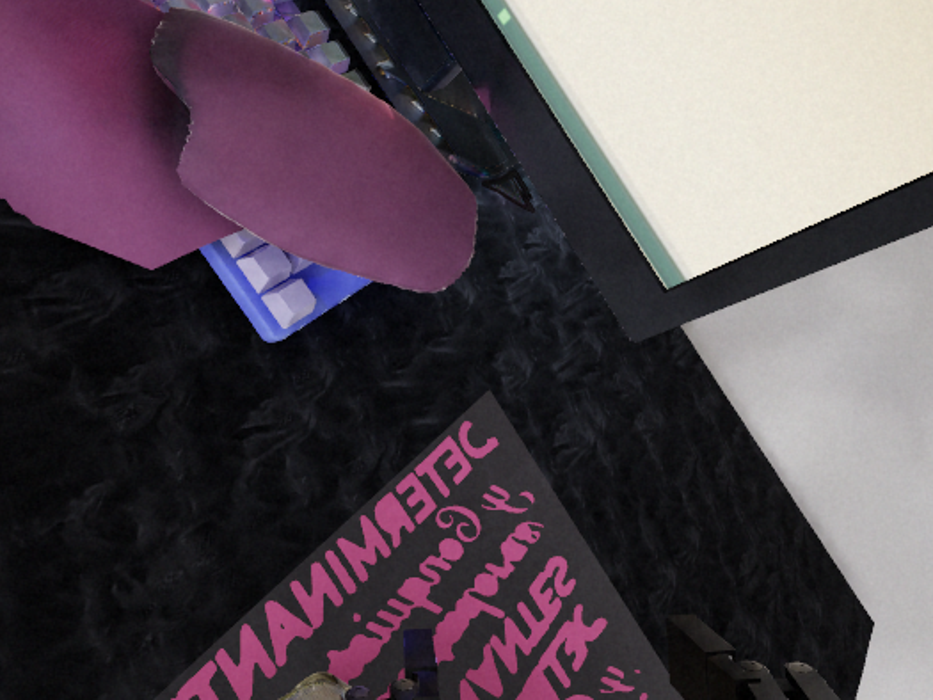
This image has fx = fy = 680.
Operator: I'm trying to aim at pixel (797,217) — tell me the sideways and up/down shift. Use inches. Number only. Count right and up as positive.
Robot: (5.1, 5.2)
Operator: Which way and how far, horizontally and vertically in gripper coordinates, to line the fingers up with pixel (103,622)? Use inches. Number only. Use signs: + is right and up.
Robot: (-5.6, -0.7)
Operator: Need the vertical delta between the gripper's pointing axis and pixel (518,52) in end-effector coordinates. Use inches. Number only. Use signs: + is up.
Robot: 8.8
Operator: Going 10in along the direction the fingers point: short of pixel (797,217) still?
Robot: No
